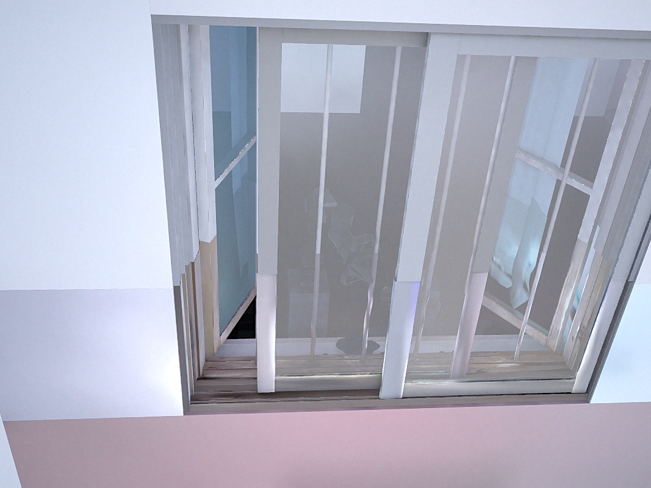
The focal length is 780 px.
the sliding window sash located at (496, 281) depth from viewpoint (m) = 2.09
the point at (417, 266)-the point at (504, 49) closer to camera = point at (504, 49)
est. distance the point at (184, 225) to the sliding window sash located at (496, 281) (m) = 0.84
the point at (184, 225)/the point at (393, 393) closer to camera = point at (184, 225)
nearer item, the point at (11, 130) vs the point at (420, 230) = point at (11, 130)
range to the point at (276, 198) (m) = 1.91
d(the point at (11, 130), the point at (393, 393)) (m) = 1.27
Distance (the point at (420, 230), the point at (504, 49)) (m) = 0.50
